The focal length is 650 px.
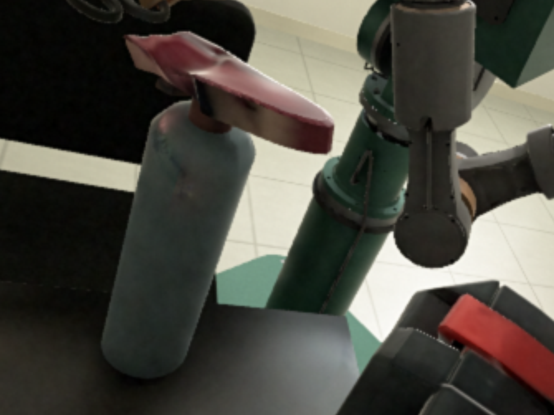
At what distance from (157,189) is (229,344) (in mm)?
196

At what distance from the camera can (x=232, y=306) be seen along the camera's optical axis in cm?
58.3

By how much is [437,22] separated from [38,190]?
861 millimetres

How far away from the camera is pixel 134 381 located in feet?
1.64

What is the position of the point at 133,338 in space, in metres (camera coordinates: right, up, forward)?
(-0.096, -0.092, 0.473)

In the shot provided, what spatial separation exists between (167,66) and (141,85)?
752mm

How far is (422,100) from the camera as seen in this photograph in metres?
0.48

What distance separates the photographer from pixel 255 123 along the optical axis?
13.62 inches

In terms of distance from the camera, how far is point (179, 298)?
44.8cm

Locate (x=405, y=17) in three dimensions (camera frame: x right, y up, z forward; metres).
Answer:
(0.092, 0.133, 0.460)

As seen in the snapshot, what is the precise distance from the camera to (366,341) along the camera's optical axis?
134.5 cm

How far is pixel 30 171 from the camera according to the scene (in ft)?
5.98

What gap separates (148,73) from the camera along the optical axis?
107.4cm

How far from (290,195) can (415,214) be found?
1.54 m

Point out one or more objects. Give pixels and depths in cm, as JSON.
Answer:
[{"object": "bottle", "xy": [172, 243], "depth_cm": 41.7}]
